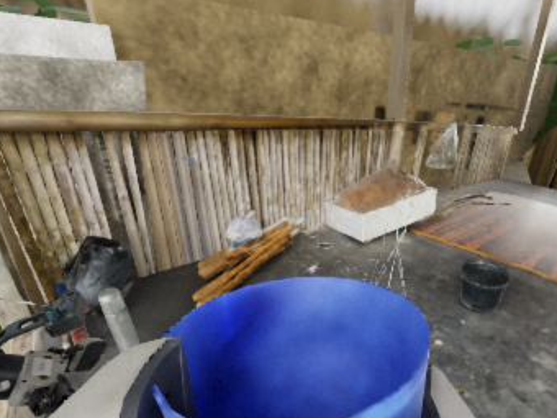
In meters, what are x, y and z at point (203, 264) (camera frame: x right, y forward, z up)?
(-0.239, 1.142, -0.202)

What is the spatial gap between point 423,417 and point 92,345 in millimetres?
619

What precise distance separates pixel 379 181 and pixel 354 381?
4.920 ft

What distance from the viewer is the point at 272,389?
0.12 meters

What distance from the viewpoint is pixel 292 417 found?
11.9 centimetres

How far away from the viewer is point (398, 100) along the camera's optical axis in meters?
1.65

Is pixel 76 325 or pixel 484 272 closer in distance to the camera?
pixel 76 325

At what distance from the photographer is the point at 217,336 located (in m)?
0.11

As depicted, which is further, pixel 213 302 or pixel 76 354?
pixel 76 354

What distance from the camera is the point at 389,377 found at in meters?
0.10

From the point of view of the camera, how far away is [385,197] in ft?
4.81

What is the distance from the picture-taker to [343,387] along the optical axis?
0.382 ft

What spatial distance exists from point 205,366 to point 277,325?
2.9 centimetres

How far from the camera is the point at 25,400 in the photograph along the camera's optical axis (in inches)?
17.90

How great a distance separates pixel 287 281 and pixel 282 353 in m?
0.03

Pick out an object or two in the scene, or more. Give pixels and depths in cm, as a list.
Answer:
- blue plastic funnel [297, 389]: 12.1 cm
- black pot [487, 277]: 93.4 cm
- white box [366, 222]: 137.2 cm

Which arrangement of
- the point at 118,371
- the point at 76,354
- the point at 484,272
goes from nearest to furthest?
the point at 118,371
the point at 76,354
the point at 484,272

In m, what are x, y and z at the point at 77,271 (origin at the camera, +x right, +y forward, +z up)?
(-0.541, 0.994, -0.187)
